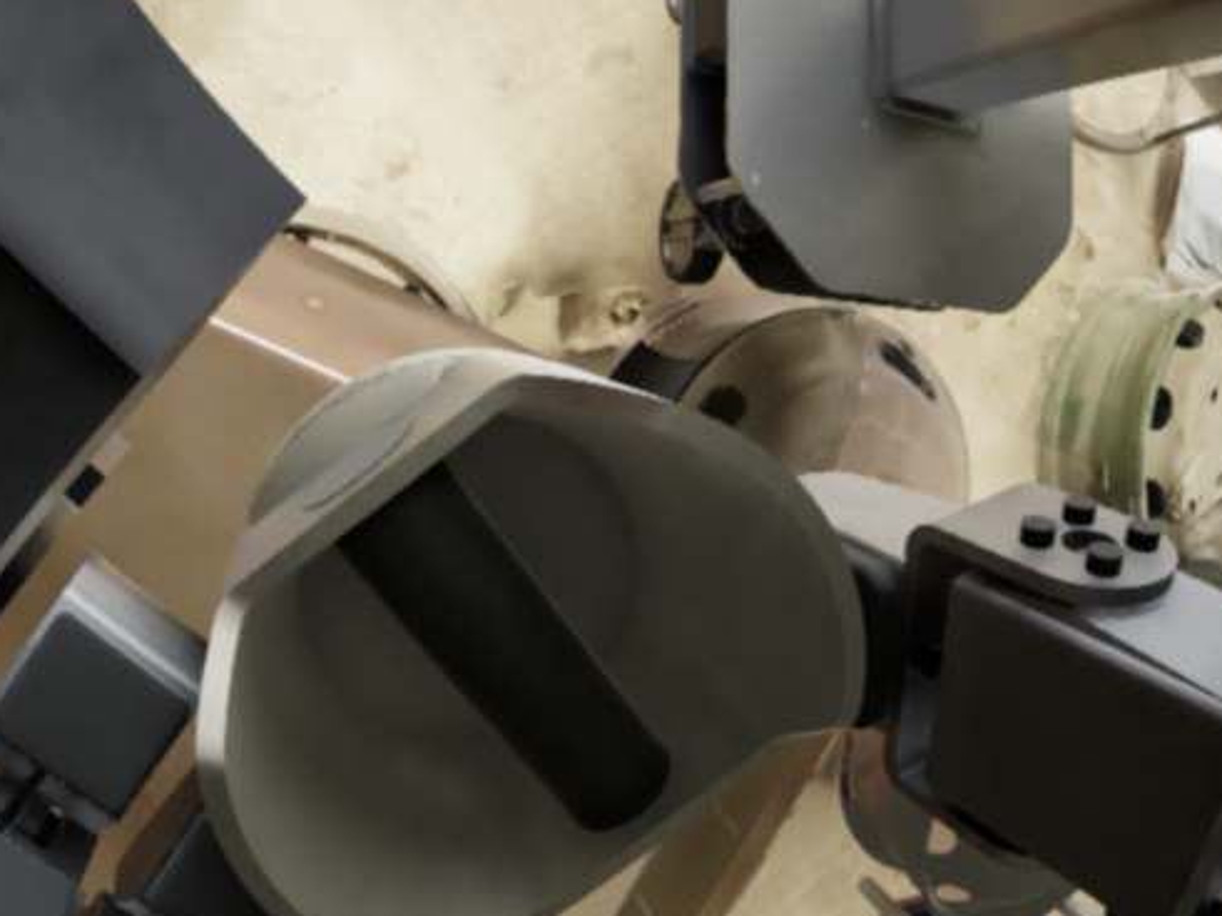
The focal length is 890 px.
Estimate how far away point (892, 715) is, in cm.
9.5
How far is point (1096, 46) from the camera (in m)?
0.635
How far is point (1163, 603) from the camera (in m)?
0.067
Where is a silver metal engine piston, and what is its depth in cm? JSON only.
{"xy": [645, 645], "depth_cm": 13.1}
